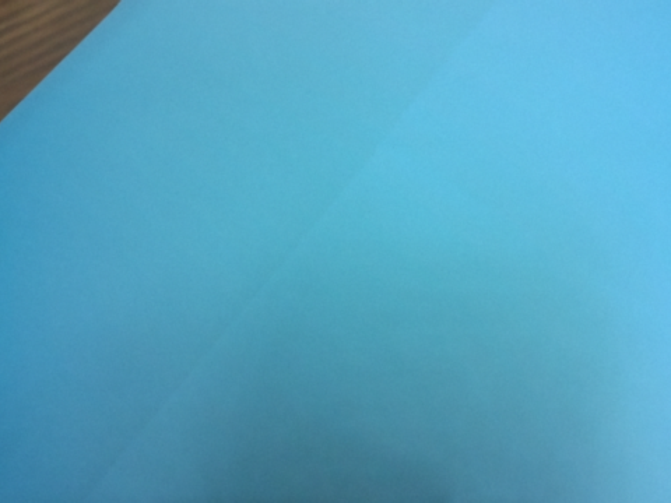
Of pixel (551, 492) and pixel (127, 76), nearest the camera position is pixel (551, 492).
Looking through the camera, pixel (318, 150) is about 13 cm away.
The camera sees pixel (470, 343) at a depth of 11 cm.
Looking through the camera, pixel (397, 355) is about 12 cm away.
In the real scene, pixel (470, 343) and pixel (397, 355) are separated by 1 cm, point to point.
